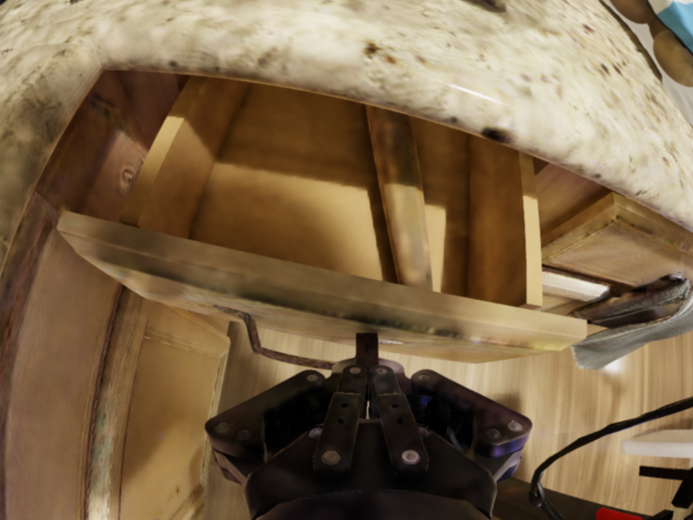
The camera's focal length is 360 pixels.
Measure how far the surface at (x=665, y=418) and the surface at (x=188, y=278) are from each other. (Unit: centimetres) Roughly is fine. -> approx. 195 cm
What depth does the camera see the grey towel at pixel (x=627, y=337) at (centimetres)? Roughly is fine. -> approx. 37 cm
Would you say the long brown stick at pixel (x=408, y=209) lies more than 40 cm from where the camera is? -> no
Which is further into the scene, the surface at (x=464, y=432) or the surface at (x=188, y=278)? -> the surface at (x=188, y=278)
